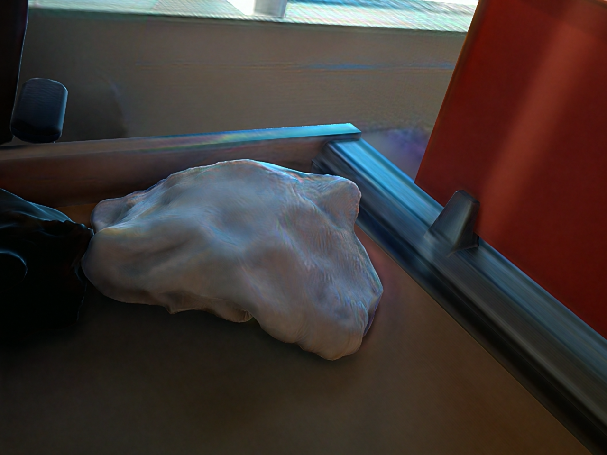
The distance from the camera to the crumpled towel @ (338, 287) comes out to 67.2 cm.
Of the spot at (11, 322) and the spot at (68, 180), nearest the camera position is the spot at (11, 322).
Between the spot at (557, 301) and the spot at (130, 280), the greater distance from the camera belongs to the spot at (557, 301).
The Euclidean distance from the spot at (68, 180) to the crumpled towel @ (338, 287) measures 38.0 cm.
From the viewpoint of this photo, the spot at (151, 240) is 63.4 cm away.
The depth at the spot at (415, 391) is 65.8 cm.
